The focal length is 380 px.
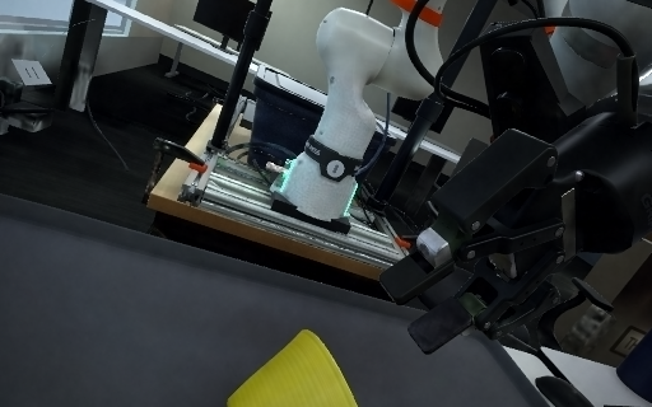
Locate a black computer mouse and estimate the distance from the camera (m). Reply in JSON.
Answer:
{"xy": [566, 393], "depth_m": 0.608}

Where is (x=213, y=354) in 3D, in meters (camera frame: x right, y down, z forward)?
(-0.120, 0.161, 0.410)

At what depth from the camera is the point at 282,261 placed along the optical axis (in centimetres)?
80.6

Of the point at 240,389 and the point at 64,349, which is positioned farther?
the point at 64,349

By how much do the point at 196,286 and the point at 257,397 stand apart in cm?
29.6

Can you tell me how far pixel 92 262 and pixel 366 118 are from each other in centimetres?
50.7

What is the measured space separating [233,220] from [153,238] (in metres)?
0.231

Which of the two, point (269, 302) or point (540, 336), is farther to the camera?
point (540, 336)

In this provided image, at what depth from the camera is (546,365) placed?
28.82 inches

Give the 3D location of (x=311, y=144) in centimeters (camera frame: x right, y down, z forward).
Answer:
(-2.9, -11.9, 77.2)

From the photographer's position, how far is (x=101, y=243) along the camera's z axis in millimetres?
495

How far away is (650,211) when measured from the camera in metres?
0.203

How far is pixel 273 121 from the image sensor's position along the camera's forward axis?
97.2cm

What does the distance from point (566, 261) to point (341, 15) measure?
58.1 cm

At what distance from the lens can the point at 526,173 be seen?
0.182 metres

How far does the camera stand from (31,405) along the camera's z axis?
0.291 m

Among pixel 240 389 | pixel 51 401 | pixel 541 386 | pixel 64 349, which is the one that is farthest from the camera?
pixel 541 386

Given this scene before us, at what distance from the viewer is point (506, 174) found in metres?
0.184
